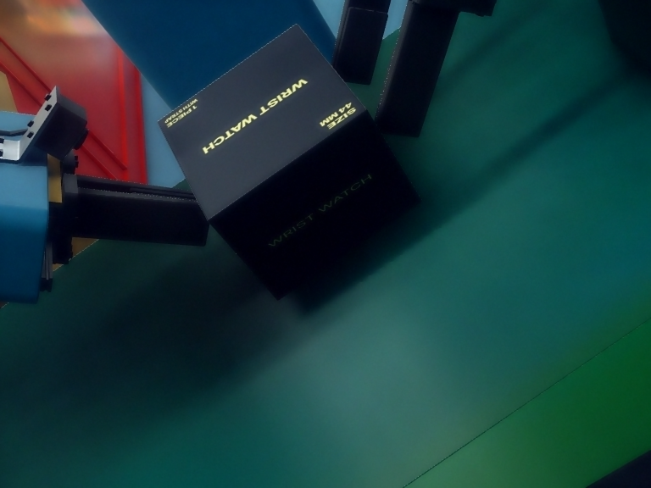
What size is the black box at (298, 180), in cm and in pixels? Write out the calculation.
True span ~ 11.5 cm
Edge pixels: (223, 74), (348, 252)
Span in the image = sqrt((348 - 223)**2 + (252 - 74)**2) = 218 px
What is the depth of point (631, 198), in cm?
49.3
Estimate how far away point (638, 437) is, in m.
0.422
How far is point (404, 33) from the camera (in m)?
0.469
